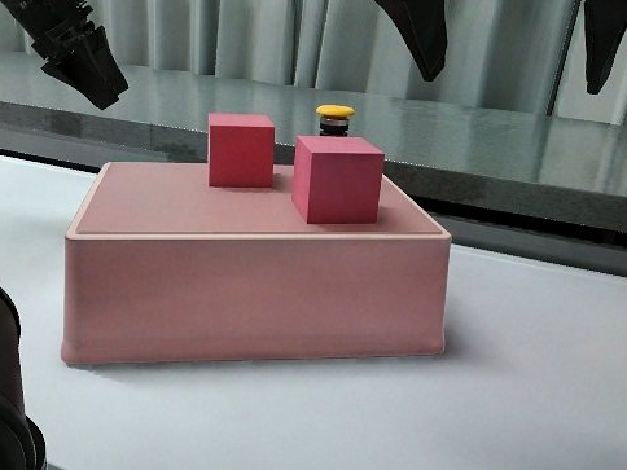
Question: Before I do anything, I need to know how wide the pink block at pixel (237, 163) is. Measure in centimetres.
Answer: The pink block at pixel (237, 163): about 6.1 cm.

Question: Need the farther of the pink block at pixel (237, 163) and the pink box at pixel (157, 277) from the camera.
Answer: That would be the pink block.

